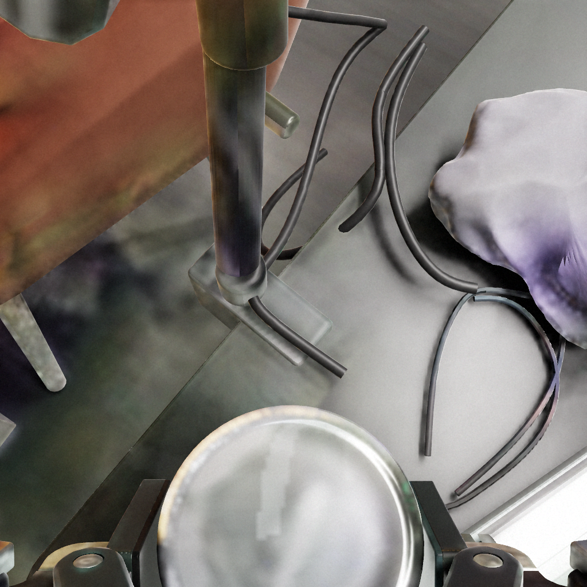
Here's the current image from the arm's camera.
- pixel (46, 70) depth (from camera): 413 mm
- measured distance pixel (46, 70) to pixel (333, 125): 808 mm
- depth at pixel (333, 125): 1177 mm
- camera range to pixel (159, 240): 1111 mm
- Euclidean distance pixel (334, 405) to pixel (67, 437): 832 mm
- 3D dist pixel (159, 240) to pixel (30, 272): 447 mm
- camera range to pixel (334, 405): 278 mm
